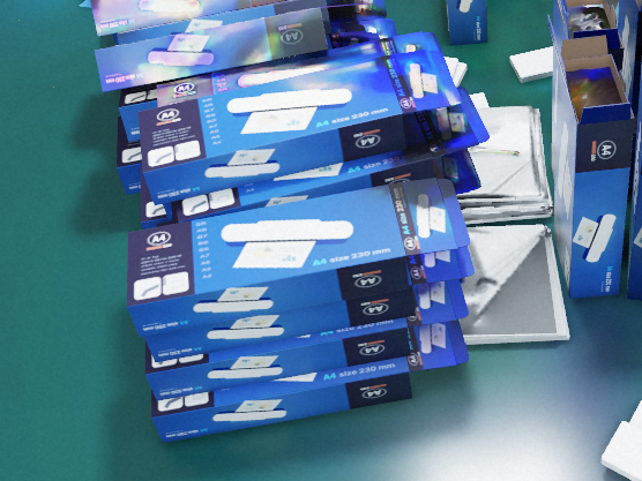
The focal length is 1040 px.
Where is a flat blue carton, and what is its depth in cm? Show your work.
Pixel: (243, 140)
Edge pixels: (142, 159), (456, 88)
Size in the image = sqrt((456 - 142)^2 + (159 - 88)^2) = 322 px
Real size: about 44.2 cm
Depth = focal length * real size / size in the image = 1040 * 44.2 / 322 = 142.8 cm
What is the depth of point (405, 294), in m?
1.374
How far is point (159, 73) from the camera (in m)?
1.629
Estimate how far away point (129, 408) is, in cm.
152.9
